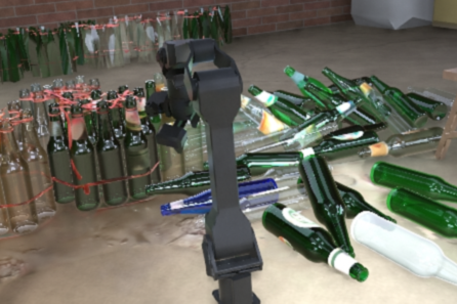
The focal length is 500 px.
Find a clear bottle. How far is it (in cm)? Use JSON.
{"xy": [390, 234], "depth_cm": 92.2}
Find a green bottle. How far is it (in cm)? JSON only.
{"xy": [449, 222], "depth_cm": 97.7}
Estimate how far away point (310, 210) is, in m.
1.16
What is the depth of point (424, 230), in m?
1.04
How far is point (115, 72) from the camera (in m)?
2.86
